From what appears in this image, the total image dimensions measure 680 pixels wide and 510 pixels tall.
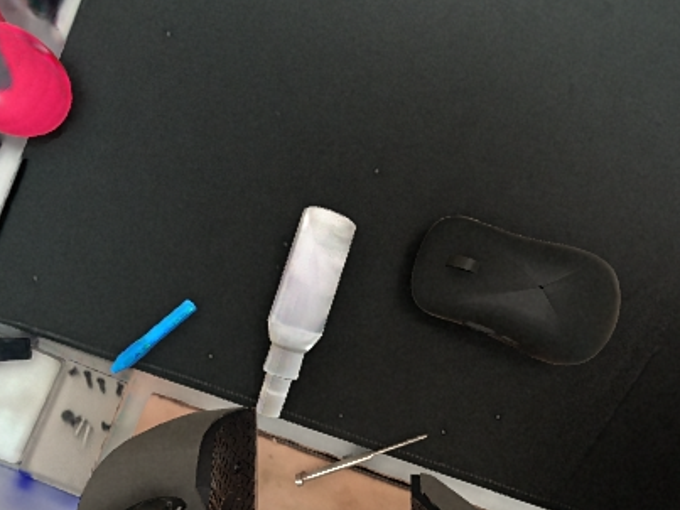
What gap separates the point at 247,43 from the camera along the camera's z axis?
0.235 meters

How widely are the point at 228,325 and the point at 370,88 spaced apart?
6.60 inches

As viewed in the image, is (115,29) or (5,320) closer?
(5,320)

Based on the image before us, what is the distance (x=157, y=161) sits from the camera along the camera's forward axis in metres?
0.220

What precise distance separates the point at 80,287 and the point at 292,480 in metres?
0.169

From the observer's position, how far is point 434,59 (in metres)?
0.234

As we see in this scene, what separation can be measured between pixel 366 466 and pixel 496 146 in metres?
0.208

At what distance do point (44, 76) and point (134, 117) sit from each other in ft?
0.138

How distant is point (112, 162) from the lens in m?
0.220

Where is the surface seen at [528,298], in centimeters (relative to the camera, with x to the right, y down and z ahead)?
(9.3, 2.4, 17.0)

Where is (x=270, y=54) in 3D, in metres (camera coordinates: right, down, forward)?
(-0.043, -0.118, 0.233)

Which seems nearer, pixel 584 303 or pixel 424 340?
pixel 584 303

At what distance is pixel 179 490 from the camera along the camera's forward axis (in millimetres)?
52

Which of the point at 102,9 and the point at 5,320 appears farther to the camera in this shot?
the point at 102,9

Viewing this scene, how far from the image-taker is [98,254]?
8.23 inches

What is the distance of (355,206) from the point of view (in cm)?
21.6

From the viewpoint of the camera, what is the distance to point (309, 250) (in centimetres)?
18.0

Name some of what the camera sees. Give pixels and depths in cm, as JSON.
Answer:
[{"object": "black computer mouse", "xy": [463, 276], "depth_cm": 18.0}, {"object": "white spray bottle", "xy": [287, 330], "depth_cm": 17.2}, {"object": "pink rounded gadget", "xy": [12, 68], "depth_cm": 18.9}]
